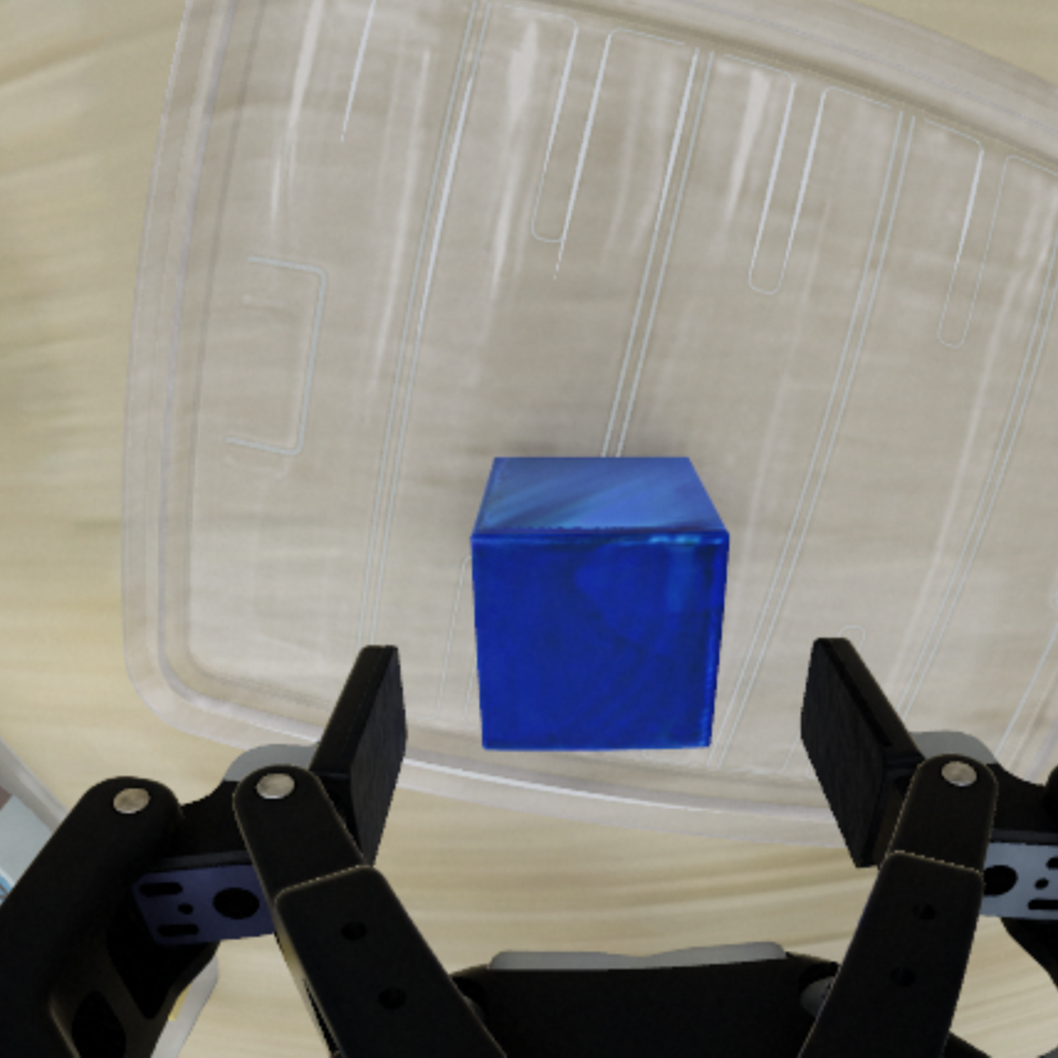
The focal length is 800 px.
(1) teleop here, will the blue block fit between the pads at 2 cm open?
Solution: no
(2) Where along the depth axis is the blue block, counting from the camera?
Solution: 14.8 cm
